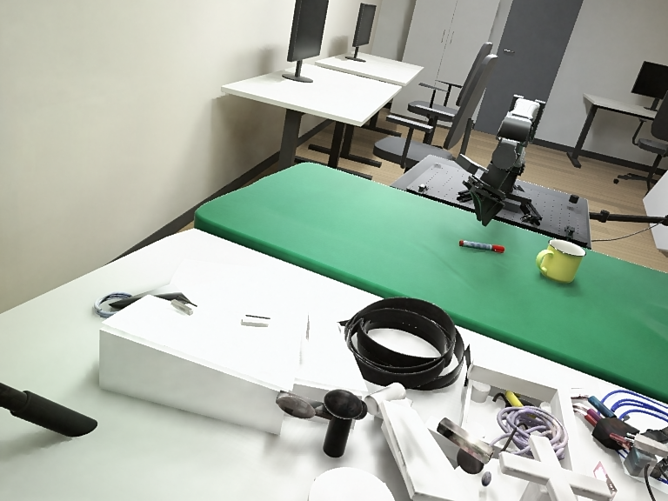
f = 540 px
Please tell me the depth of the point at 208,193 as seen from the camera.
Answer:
3.11 m.
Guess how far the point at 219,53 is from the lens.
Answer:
2.75 m.
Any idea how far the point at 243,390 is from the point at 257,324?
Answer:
0.20 m.
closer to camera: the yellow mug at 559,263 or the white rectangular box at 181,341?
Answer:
The white rectangular box.
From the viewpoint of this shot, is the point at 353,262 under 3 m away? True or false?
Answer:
True.
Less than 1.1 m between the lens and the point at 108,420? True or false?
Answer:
True.
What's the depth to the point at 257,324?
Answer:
0.95 m.
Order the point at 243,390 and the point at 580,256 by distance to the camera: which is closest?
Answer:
The point at 243,390.
